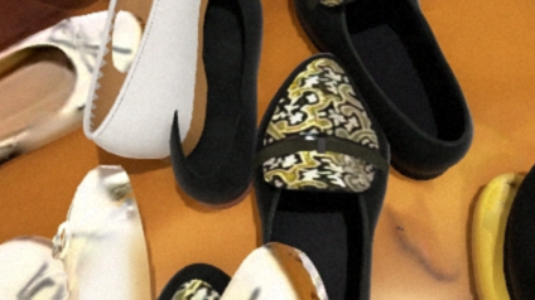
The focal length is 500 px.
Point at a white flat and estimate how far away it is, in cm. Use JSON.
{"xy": [123, 127], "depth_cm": 29.4}
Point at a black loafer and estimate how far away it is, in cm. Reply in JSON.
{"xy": [370, 22], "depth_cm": 39.2}
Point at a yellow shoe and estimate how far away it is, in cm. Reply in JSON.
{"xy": [488, 206], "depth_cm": 31.1}
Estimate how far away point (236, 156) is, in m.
0.298
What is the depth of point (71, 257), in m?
0.259
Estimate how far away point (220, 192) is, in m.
0.295
